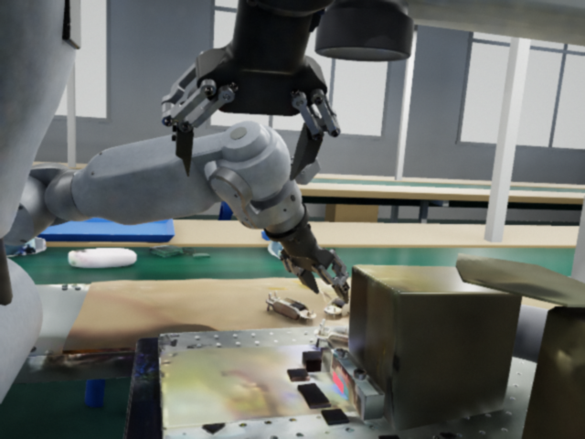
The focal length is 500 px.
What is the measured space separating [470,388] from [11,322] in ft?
1.41

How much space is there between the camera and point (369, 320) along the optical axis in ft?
1.71

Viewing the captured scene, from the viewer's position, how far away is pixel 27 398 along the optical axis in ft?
5.83

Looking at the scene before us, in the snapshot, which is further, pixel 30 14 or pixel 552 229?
pixel 552 229

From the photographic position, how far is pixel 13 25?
321 mm

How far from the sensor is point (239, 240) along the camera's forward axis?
1350 mm

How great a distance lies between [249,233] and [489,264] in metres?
1.07

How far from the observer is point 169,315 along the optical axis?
2.643ft

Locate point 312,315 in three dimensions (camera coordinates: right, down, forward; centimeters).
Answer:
(3.2, 15.4, 81.5)

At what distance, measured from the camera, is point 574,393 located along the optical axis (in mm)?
323

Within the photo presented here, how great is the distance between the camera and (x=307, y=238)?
28.59 inches

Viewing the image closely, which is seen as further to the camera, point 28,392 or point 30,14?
point 28,392

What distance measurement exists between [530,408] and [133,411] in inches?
14.03

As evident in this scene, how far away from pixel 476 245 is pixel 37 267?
1171 millimetres

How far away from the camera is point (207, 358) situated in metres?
0.59

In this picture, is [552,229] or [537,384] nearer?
[537,384]

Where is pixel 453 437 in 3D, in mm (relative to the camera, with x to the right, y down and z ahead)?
(149, 202, 468)
